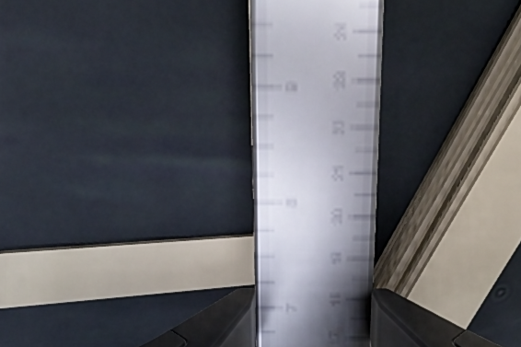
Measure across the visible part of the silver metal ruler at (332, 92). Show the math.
Physical size ≈ 2.6 cm
Opposite edges: (251, 92), (380, 92)
Size in pixels = 380 − 251 = 129 px
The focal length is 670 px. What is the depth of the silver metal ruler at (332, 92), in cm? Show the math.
Distance from the camera = focal length × physical size / size in pixels = 670 × 2.6 / 129 = 13.5 cm
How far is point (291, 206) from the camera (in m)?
0.142
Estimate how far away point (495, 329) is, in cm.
23.4
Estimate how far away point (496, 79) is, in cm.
18.2
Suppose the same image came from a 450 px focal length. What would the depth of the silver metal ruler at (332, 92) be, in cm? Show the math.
Distance from the camera = focal length × physical size / size in pixels = 450 × 2.6 / 129 = 9.1 cm
